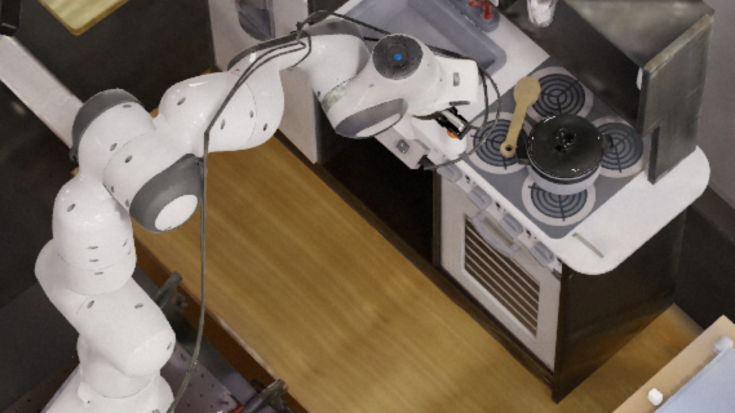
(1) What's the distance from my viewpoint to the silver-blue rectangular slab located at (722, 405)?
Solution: It's roughly 3.79 meters from the lens.
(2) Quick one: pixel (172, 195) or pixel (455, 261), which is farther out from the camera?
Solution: Pixel (455, 261) is the farther one.
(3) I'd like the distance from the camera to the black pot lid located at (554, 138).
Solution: Depth: 4.54 meters.
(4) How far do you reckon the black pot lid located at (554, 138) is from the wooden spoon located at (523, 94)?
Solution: About 0.15 meters apart.
